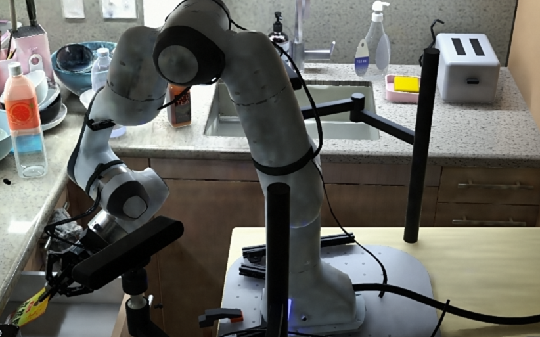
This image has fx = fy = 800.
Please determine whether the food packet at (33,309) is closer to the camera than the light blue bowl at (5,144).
Yep
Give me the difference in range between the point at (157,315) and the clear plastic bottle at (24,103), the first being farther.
0.60 meters
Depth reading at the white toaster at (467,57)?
2.42 meters
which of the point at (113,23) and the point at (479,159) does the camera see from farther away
The point at (113,23)
